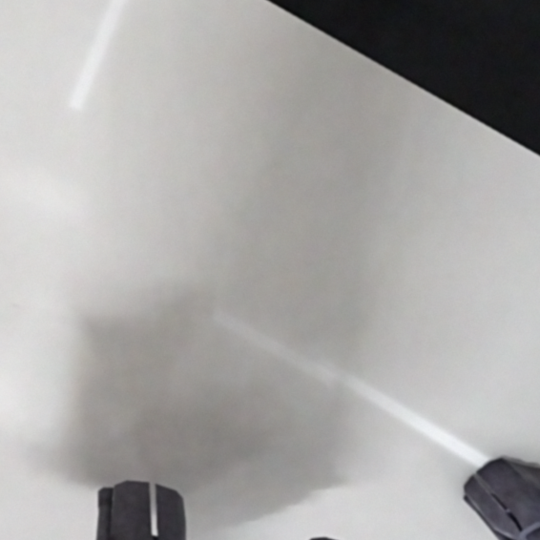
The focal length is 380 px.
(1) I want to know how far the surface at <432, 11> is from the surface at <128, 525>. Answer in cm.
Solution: 47.5 cm.
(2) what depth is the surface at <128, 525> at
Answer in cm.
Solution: 8.6 cm.
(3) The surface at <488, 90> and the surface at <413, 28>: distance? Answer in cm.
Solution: 10.3 cm.
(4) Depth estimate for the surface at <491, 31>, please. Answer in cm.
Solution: 44.9 cm.
